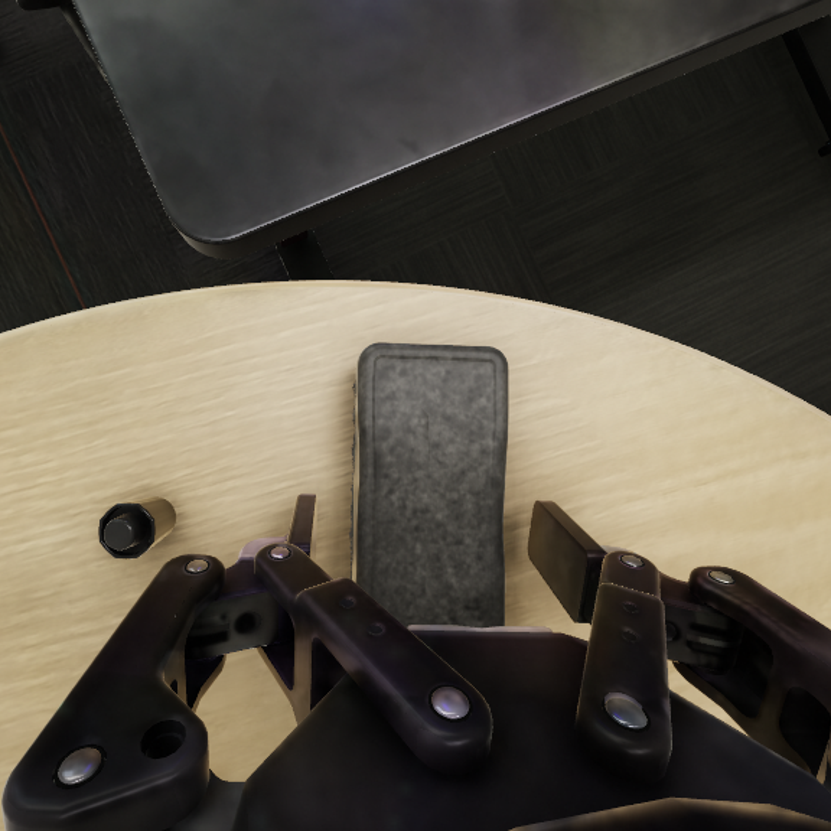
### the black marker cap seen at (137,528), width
1.7 cm.

